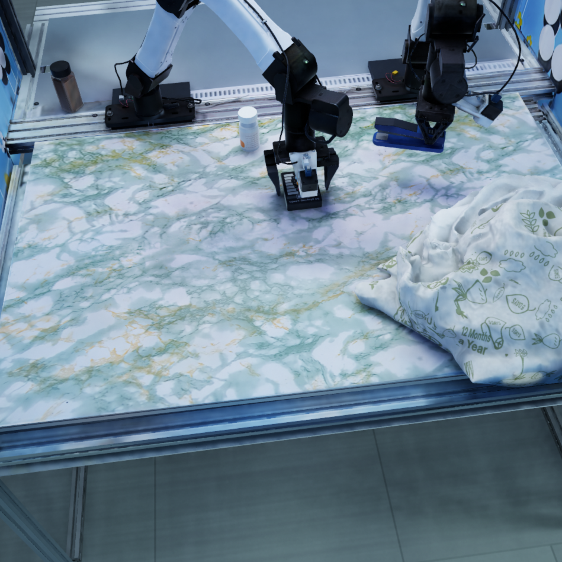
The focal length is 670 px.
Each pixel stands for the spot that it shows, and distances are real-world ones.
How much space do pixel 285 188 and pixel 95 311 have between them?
440 millimetres

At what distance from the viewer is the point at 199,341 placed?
1.115m

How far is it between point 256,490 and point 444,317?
91.2 centimetres

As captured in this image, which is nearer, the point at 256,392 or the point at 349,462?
the point at 256,392

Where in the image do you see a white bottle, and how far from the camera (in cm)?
(247, 137), 139.1 cm

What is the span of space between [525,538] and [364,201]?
3.138ft

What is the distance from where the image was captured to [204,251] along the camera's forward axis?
48.95 inches

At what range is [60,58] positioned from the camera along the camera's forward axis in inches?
65.77

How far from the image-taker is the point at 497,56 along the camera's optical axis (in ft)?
5.308

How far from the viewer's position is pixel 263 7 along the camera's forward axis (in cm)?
179.8

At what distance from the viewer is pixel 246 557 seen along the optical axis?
1.625 meters

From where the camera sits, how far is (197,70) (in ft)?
5.311

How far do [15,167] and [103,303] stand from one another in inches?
19.87

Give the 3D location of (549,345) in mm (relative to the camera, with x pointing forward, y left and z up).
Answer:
(998, -402, -97)

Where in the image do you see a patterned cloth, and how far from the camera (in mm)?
(526,266), 1025 mm

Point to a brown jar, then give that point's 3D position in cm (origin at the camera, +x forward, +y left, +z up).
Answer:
[70,100], at (149.7, 47.4, 40.6)

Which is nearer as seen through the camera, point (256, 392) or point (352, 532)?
point (256, 392)

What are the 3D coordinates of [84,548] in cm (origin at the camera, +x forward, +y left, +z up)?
(165.0, 48.9, -66.5)

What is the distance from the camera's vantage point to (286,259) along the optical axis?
1.226 metres

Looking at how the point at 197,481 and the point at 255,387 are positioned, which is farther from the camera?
the point at 197,481
